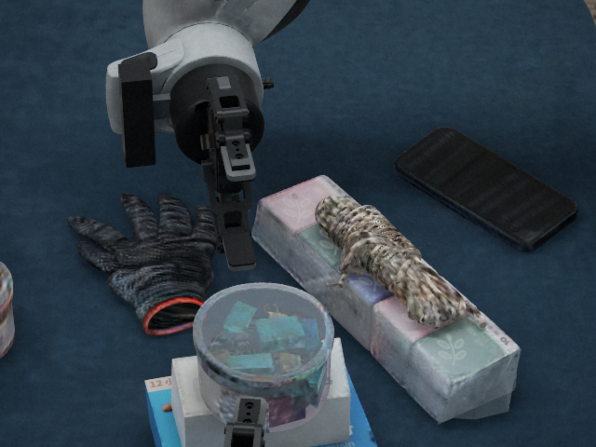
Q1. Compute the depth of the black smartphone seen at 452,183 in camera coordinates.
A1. The camera is 187 cm from the black smartphone seen at 452,183.

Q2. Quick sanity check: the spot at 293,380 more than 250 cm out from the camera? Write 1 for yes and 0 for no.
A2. 0

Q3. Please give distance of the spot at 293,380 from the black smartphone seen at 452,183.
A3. Best guess: 45 cm.

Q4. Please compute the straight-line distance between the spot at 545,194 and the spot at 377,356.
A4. Close to 26 cm.

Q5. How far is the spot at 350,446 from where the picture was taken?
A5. Close to 157 cm.

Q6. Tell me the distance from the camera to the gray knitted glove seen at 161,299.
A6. It's roughly 173 cm from the lens.

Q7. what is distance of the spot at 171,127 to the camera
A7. Maybe 171 cm.

